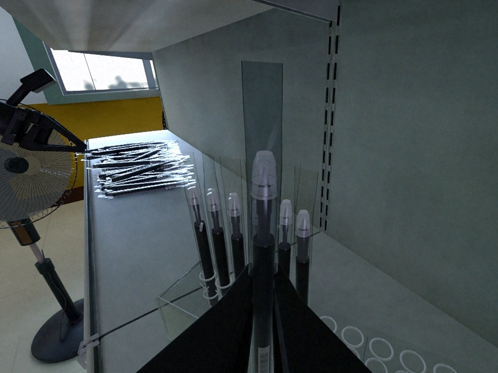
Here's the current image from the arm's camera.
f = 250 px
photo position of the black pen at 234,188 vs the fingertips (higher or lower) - Higher.
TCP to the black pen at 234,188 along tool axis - 2.2 inches.
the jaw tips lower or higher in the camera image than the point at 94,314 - Higher.
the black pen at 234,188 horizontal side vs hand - Left.
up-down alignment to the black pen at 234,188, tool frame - Up: 0.7 inches.
